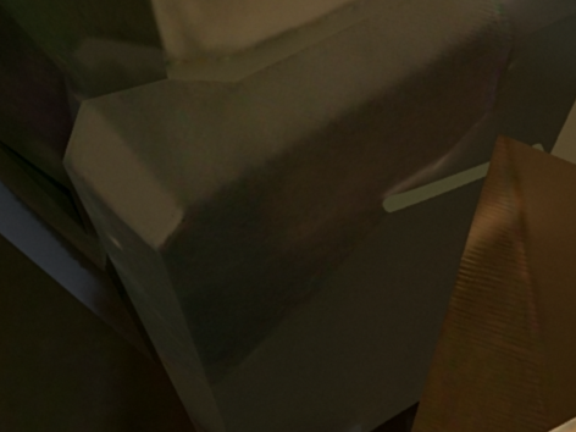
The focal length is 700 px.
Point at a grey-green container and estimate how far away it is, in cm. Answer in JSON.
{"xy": [328, 183], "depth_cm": 34.6}
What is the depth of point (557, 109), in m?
0.442
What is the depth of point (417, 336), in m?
0.668
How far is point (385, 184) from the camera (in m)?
0.385
